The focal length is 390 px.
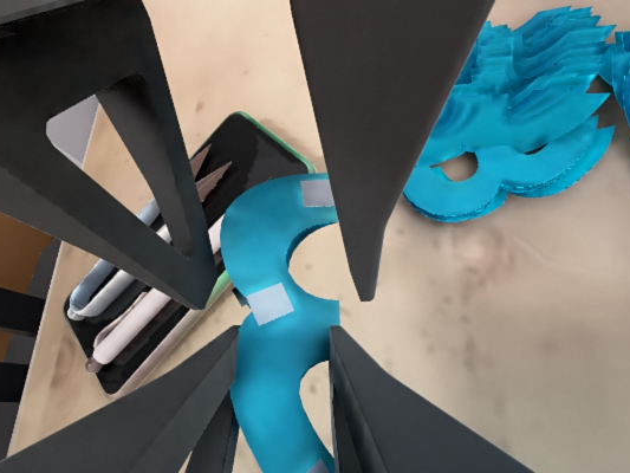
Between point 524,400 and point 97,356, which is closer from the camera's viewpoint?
point 524,400

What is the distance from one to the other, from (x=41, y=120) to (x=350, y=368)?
0.227 ft

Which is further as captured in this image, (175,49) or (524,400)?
(175,49)

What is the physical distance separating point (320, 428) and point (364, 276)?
11.9 cm

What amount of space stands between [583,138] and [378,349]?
136 millimetres

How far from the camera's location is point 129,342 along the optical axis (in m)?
0.21

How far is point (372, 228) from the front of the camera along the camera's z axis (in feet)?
0.23

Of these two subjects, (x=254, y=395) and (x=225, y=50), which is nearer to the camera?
(x=254, y=395)

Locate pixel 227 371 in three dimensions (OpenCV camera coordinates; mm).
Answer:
(-18, 28, 81)

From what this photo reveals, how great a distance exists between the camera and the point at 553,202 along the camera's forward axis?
0.604 ft

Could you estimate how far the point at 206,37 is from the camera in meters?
0.31

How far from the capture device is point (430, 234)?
0.638 feet

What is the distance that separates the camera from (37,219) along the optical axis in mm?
70

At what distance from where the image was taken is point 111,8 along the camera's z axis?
0.09 m

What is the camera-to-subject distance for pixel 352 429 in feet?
0.20

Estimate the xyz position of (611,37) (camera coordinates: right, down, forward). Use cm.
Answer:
(15.6, -10.5, 20.8)

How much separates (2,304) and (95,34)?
0.60 metres
